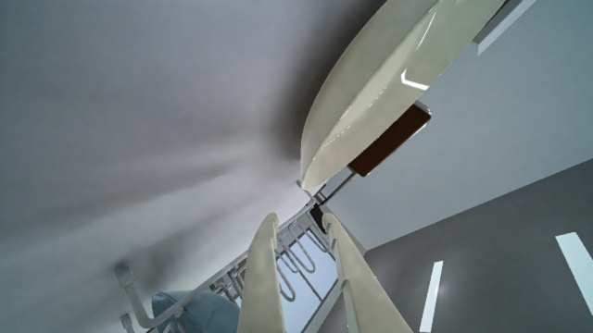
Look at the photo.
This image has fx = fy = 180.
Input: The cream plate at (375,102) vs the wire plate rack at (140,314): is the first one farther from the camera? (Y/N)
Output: Y.
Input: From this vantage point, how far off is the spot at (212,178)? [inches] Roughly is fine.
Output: Depth: 4 inches.
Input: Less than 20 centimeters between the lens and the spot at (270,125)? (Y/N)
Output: Y.
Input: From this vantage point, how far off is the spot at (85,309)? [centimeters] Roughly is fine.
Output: Around 12 centimeters.
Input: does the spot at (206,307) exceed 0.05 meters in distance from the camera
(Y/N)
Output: Y.
